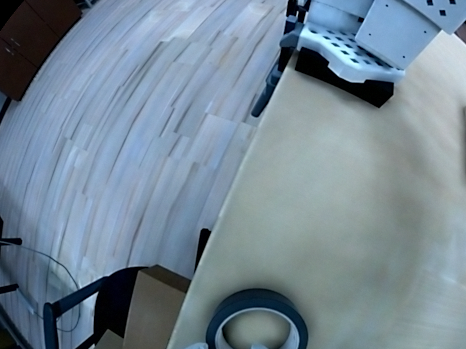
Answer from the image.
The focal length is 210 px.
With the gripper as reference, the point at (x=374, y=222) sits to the right.
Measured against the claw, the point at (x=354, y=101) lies right.
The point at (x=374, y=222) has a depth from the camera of 13cm.
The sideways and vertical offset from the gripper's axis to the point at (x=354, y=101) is 9cm to the right and 16cm up.
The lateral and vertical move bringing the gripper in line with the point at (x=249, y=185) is 1cm to the right and 9cm up.
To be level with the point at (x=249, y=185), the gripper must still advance 3cm.
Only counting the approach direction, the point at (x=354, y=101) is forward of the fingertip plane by 3cm.
